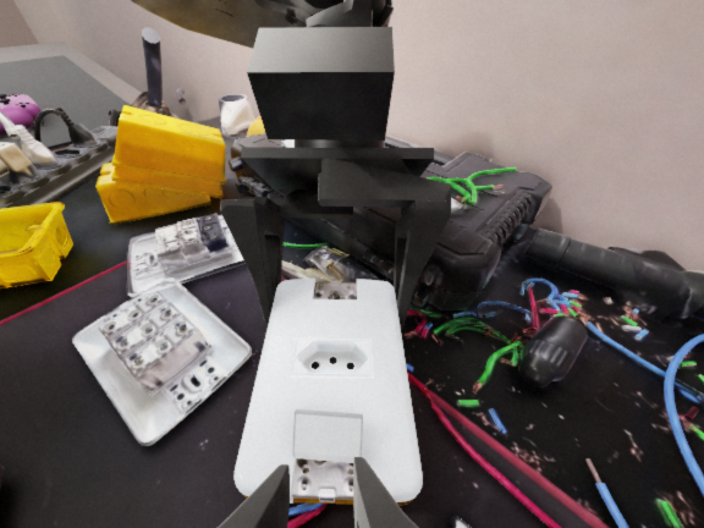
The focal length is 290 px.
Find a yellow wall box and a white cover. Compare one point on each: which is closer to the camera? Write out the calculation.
Yellow wall box: at (131, 207), depth: about 32.7 cm
White cover: at (322, 427), depth: about 11.7 cm
Comparison: 11.7 < 32.7
Answer: white cover
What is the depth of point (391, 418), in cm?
13.2
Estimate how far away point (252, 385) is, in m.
0.197
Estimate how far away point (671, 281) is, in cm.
22.1
